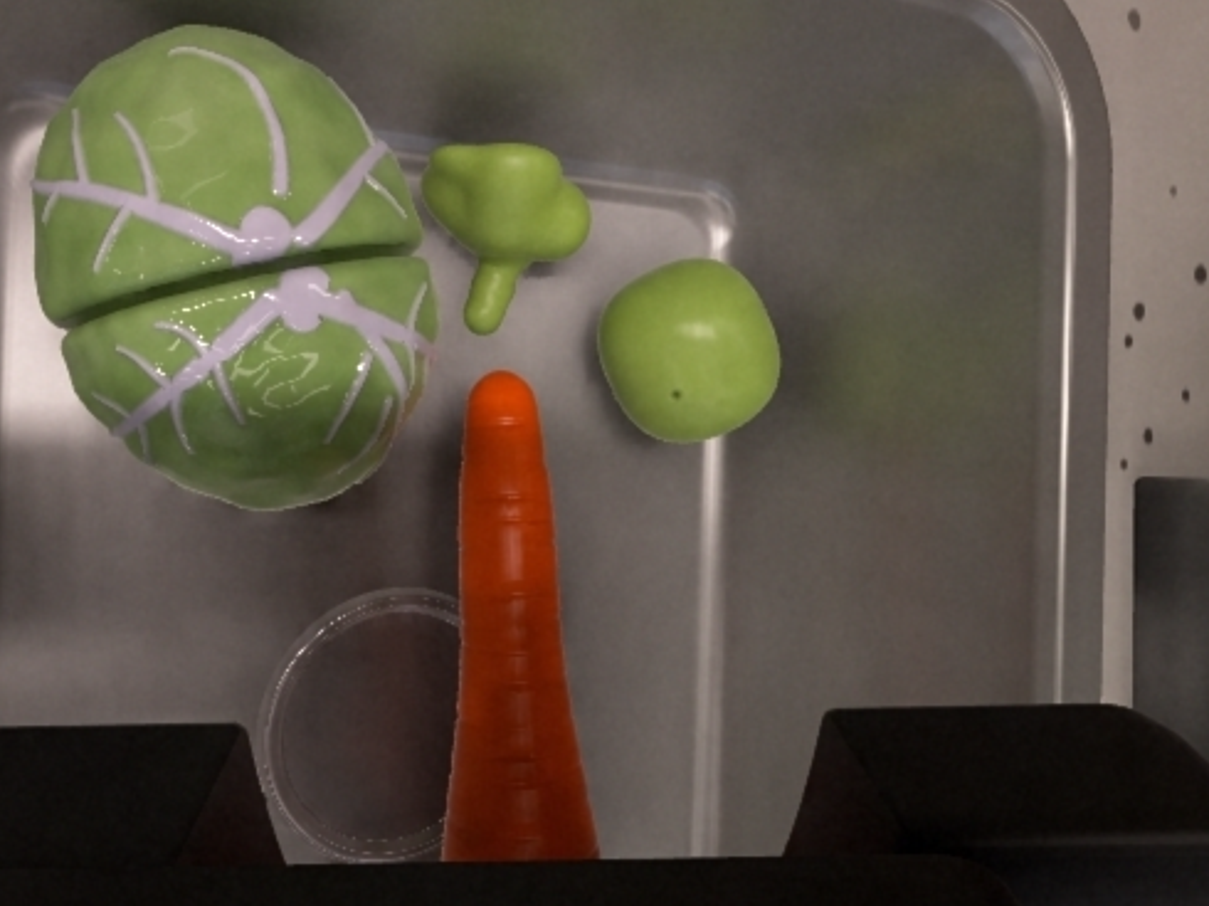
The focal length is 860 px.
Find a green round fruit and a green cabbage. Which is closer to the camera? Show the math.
Green round fruit: at (689, 329), depth ≈ 15.2 cm
Green cabbage: at (267, 297), depth ≈ 10.3 cm
Depths: 10.3 < 15.2
Closer to the camera: green cabbage
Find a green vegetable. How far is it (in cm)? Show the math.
Position in the image: (529, 206)
Edges: (459, 242), (586, 198)
Size in pixels = √((586 - 459)² + (242 - 198)²) = 134 px
Physical size ≈ 2.5 cm
Distance = focal length · physical size / size in pixels = 860 · 2.5 / 134 = 16.0 cm
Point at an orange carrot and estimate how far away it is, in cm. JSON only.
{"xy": [504, 768], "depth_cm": 13.4}
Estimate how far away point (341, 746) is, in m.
0.159
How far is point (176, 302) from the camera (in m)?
0.102
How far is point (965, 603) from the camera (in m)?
0.141
